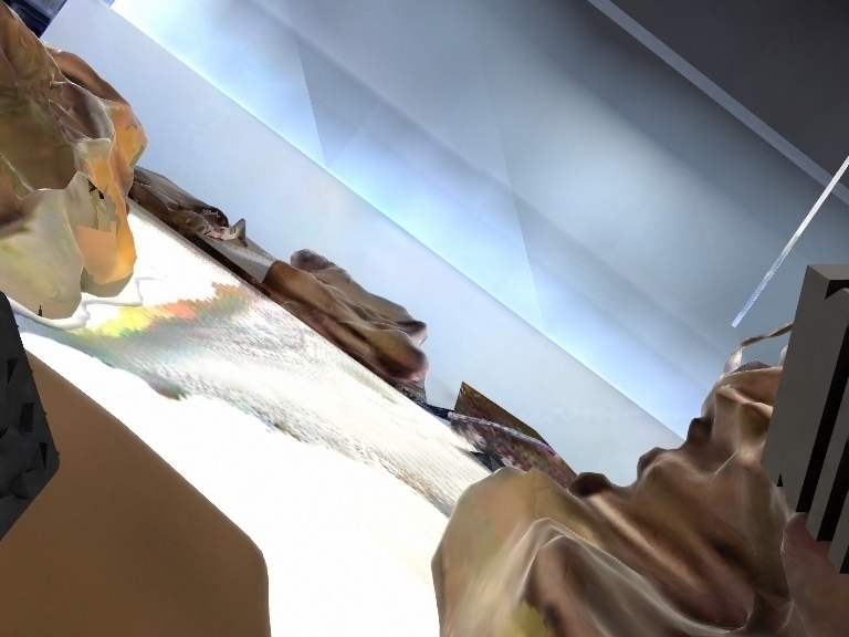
**gripper to the spot at pixel (830, 604) move?? left right up down fwd back
Answer in centimetres. Positive means left and up and forward.**
(-16.8, -18.8, +13.6)

**For the fingers to point straight at the spot at pixel (815, 629), how much horizontal and vertical travel is needed (centimetres)? Positive means left and up.**
(-17.3, -21.3)

**Do you know how far the fingertips are from the spot at pixel (258, 550) (centimetres)?**
25.5

